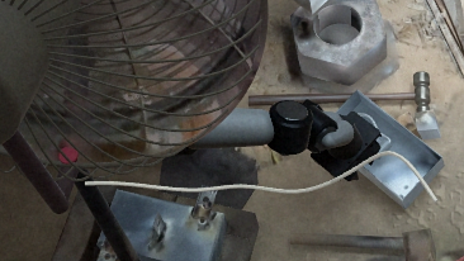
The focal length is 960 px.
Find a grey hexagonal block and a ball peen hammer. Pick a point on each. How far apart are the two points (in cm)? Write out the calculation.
Grey hexagonal block: pixel (356, 36), depth ~ 176.3 cm
Ball peen hammer: pixel (421, 90), depth ~ 165.9 cm
Difference in the image plane ~ 13.4 cm
Depth difference = 176.3 - 165.9 = 10.4 cm
Distance = sqrt(difference in the image plane**2 + depth difference**2) = sqrt(13.4**2 + 10.4**2) = 17.0 cm
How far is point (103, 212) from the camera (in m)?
1.248
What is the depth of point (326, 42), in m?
1.767
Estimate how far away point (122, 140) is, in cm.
109.8
